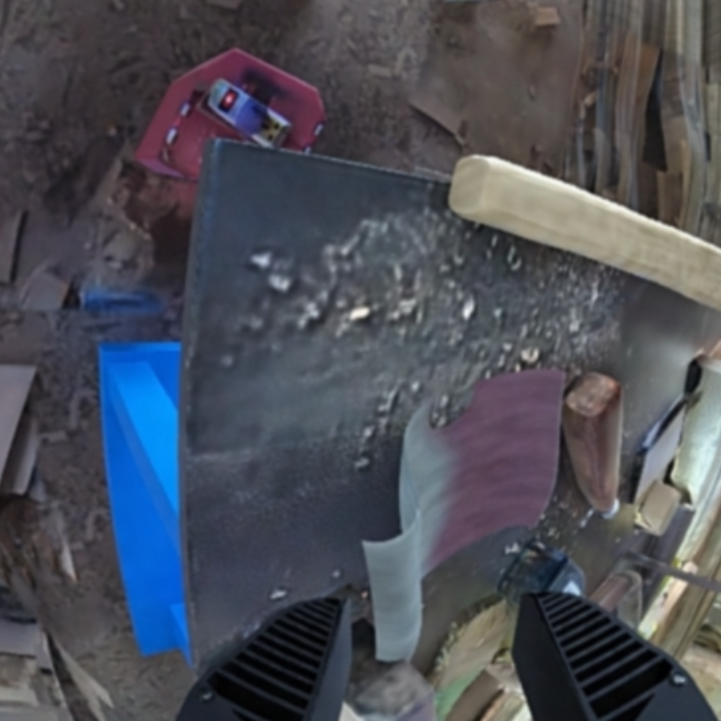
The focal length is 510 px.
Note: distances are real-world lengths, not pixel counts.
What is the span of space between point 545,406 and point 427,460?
0.062 meters

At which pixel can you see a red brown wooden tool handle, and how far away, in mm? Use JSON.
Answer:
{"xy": [595, 469], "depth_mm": 267}

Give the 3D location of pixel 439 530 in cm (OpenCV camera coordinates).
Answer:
(3.4, 7.8, 22.1)

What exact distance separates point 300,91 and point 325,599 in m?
0.710

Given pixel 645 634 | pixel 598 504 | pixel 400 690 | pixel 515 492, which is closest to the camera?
pixel 400 690

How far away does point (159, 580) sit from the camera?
3.235 ft

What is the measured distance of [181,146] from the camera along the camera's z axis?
60.1 centimetres

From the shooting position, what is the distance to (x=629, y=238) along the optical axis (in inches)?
8.36

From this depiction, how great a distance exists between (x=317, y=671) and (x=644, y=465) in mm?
371

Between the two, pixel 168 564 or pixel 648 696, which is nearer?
pixel 648 696

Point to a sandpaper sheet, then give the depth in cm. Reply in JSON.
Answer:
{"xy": [465, 495], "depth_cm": 22.3}

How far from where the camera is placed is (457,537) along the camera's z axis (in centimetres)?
23.2

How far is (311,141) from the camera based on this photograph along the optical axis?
0.703 meters

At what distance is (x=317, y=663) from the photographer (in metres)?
0.092

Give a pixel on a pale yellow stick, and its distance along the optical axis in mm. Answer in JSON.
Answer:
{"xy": [634, 243], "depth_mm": 217}

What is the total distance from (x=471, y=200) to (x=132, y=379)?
718mm

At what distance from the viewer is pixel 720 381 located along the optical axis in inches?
14.74

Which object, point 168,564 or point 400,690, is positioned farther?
point 168,564

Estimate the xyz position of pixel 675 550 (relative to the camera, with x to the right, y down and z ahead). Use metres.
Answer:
(0.384, 0.260, 0.530)

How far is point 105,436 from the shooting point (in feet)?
2.744
